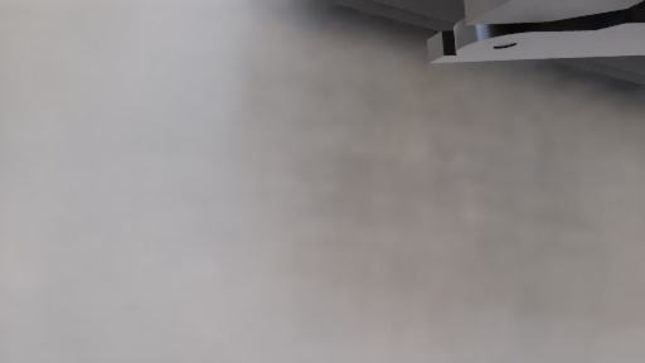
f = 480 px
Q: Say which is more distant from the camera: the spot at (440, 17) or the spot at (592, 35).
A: The spot at (440, 17) sits farther back.
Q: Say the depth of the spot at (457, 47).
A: About 6.3 cm.
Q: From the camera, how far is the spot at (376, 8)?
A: Somewhere near 18.0 cm.
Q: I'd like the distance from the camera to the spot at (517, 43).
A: I'd say 6.3 cm.
